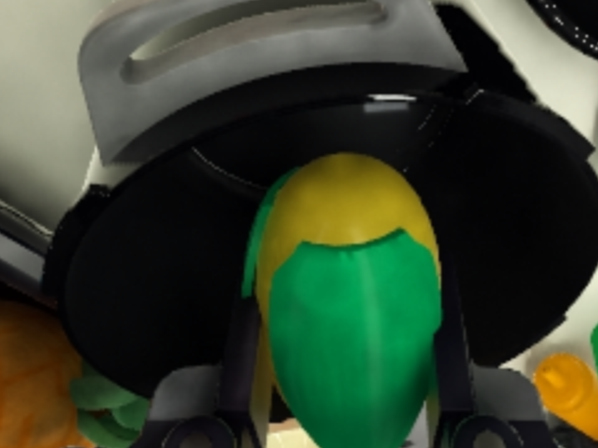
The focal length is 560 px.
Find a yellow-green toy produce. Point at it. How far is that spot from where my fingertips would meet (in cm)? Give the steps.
Where the fingertips would meet: pixel (350, 270), depth ~ 13.2 cm
Yellow-green toy produce: pixel (374, 260), depth ~ 9.5 cm
Ahead = object depth - fingertip depth = 9.5 - 13.2 = -3.7 cm
Right of the fingertips ~ 0.5 cm
Down from the fingertips ~ -0.8 cm
Straight-line distance = sqrt(ahead**2 + right**2 + down**2) = sqrt((-3.7)**2 + 0.5**2 + (-0.8)**2) = 3.8 cm
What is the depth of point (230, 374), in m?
0.102
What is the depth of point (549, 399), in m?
0.330
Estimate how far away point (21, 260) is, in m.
0.168
